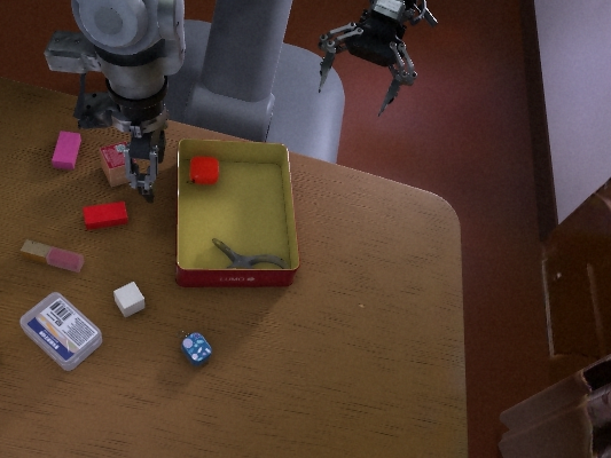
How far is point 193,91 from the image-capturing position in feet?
4.522

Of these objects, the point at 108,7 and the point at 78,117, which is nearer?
the point at 108,7

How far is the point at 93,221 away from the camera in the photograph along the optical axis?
2.889 feet

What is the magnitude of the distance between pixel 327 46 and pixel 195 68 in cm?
77.5

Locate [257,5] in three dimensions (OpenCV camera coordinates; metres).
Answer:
(-0.108, -0.504, 1.338)

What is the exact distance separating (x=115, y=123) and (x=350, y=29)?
352 millimetres

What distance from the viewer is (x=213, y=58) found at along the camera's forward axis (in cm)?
136.8

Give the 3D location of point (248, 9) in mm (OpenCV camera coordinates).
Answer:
(-129, -494, 1339)

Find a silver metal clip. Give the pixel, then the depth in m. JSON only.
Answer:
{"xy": [242, 265], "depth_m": 0.887}

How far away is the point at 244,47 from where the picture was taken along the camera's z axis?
1360 millimetres

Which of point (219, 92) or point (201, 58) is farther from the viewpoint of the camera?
point (201, 58)

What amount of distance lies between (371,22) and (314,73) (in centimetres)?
78.2

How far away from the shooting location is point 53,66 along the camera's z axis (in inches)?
25.96

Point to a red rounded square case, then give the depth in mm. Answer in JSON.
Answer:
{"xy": [198, 175], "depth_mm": 957}

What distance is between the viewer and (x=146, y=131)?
733 millimetres

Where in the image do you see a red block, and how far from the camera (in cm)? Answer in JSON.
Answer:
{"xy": [111, 213], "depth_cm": 89.3}

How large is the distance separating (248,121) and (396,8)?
0.653 m

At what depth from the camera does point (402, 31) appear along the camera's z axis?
33.89 inches

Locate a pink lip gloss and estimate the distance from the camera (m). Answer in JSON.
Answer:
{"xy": [62, 258], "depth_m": 0.838}

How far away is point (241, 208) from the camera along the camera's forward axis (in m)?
0.964

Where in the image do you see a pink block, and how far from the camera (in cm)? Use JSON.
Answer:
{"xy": [67, 144], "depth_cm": 94.0}
